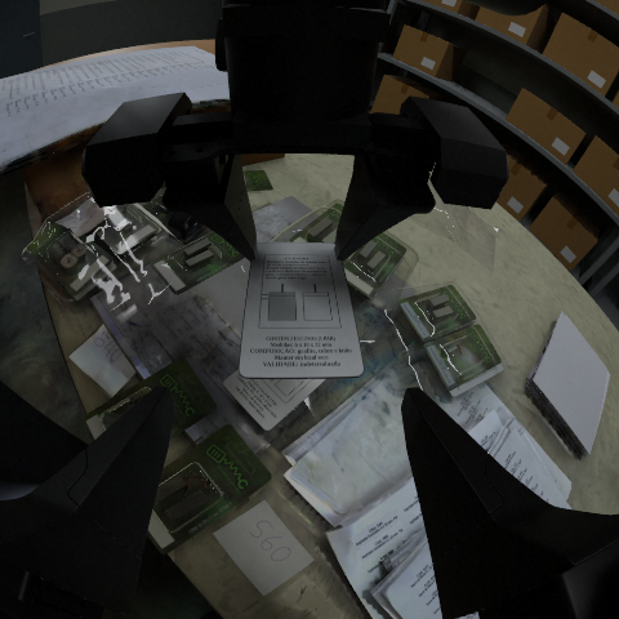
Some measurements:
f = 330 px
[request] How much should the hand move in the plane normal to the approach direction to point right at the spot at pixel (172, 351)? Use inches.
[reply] left by 4.2 inches, then down by 3.7 inches
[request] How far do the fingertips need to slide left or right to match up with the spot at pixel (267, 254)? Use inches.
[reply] left by 0.6 inches
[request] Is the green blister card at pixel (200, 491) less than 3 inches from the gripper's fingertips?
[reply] no
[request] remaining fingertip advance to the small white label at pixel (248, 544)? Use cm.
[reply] ~0.5 centimetres
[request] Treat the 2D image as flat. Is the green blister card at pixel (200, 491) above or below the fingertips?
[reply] below
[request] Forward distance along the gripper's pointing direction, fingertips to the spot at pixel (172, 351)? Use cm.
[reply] ~13.9 centimetres
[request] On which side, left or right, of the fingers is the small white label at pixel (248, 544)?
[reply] left
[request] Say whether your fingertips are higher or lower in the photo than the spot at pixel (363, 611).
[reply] higher
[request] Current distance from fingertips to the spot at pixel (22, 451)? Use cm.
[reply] ~39.2 centimetres
